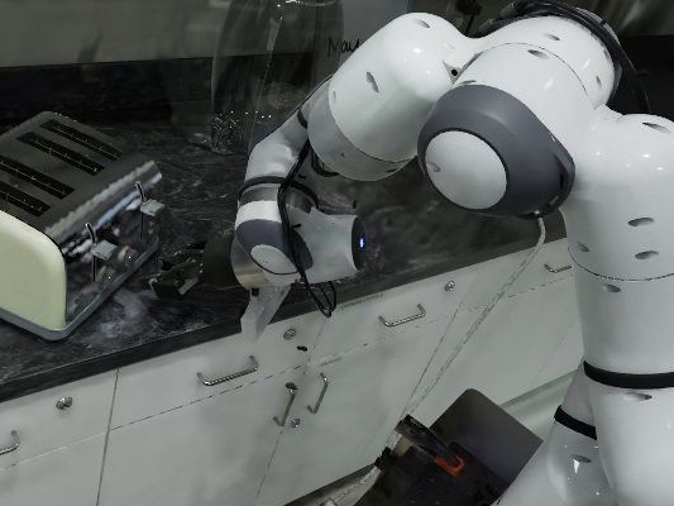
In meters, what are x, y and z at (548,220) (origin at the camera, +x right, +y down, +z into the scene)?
(0.459, -0.070, 1.649)

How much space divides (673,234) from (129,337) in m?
0.754

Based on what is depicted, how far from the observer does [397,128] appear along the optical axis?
2.149ft

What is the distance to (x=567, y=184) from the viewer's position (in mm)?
555

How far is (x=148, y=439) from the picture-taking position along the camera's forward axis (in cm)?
126.1

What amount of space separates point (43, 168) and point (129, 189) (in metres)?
0.117

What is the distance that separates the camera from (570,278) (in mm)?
1898

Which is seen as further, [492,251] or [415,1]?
[415,1]

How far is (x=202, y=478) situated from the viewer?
146.9cm

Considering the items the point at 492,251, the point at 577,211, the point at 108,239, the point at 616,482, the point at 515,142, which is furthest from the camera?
the point at 492,251

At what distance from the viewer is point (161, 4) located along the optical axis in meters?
1.421

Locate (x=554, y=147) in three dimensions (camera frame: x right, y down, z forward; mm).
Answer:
(156, -76, 545)

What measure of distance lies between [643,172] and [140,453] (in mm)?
997

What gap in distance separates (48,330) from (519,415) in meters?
1.697

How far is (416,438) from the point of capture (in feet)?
3.588

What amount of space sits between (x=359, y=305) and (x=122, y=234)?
47.9 centimetres

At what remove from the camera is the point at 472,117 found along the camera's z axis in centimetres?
53.9

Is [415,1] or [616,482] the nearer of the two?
[616,482]

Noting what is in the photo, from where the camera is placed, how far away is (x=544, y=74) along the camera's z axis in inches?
22.20

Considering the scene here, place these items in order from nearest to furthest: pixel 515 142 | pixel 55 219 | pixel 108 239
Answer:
pixel 515 142 → pixel 55 219 → pixel 108 239

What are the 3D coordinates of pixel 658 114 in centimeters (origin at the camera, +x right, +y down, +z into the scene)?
(97.5, -42.1, 231.6)

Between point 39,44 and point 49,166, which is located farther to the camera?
point 39,44

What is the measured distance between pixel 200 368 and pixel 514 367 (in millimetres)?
1150
